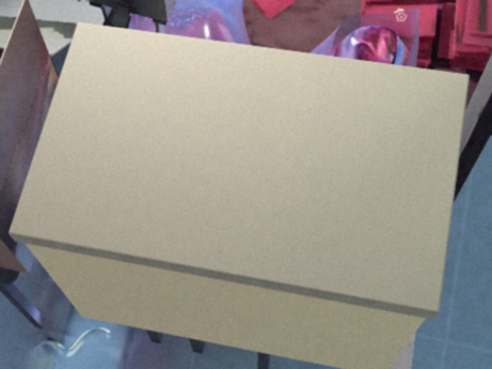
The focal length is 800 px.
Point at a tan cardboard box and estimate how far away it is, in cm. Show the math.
Position in the image: (355, 185)
Edges: (39, 138), (454, 197)
Span in pixels = √((454 − 39)² + (197 − 138)²) = 419 px
True span ≈ 60.4 cm
Distance = focal length × true span ÷ span in pixels = 800 × 60.4 ÷ 419 = 115.3 cm
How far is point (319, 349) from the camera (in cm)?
140.3
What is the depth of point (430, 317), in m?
1.071
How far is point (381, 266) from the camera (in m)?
1.076
